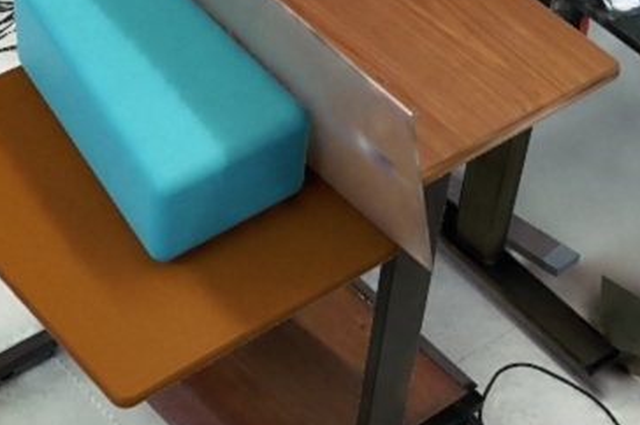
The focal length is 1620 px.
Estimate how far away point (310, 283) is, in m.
1.87
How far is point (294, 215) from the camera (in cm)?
194.2
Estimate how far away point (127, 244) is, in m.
1.89
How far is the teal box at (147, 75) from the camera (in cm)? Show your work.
Actual span ≈ 22.4 cm
Edge pixels: (66, 130), (219, 27)
Span in pixels = sqrt((219 - 66)^2 + (130 - 27)^2) = 184 px
Depth = focal length * actual span / span in pixels = 1620 * 22.4 / 184 = 197.2 cm
